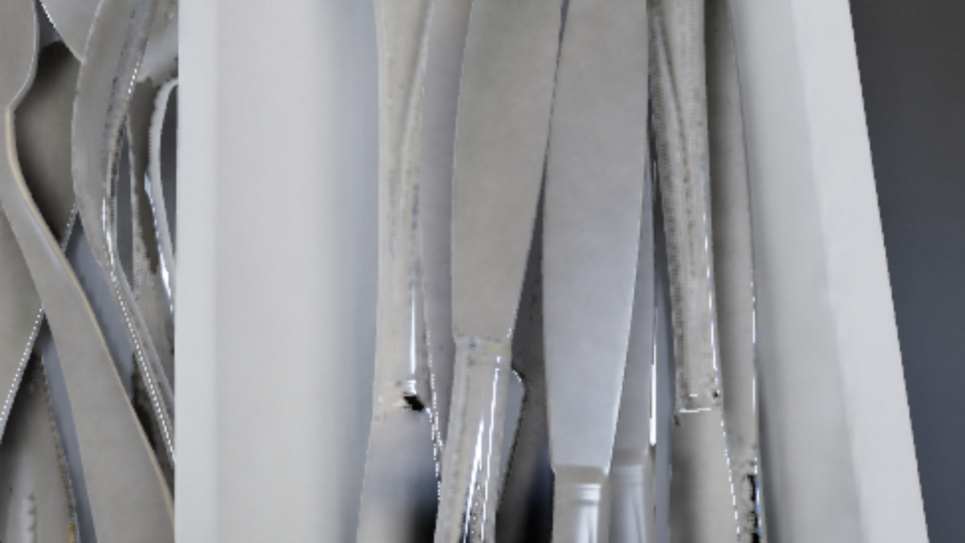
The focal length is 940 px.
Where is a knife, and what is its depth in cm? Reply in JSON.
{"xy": [500, 58], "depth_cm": 17.3}
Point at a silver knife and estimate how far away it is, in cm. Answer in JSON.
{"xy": [593, 264], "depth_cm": 16.4}
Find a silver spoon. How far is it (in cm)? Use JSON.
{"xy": [121, 36], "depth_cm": 14.2}
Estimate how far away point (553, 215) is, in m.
0.166
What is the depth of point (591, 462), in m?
0.158
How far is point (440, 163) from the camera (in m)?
0.171
